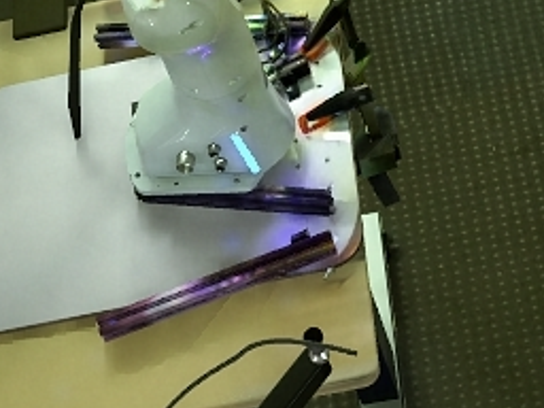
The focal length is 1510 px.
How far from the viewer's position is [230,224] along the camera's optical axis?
1924 mm

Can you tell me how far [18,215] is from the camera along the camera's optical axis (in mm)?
2010

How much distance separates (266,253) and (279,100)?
0.656 feet

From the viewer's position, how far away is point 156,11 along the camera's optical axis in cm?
159.3

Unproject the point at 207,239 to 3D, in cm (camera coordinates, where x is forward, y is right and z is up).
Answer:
(192.0, -8.1, -4.4)

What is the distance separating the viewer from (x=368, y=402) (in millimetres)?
2517

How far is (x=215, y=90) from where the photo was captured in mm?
1799

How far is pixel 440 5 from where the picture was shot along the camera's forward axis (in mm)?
3059

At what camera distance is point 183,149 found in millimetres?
1883

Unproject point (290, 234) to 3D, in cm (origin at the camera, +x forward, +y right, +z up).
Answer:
(189.4, 2.3, -3.9)

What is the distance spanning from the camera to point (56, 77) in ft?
6.990

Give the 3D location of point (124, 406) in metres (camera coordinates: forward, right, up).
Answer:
(1.825, -0.175, -0.242)

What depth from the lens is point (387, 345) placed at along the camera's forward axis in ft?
8.163

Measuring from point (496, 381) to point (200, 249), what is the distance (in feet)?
2.792
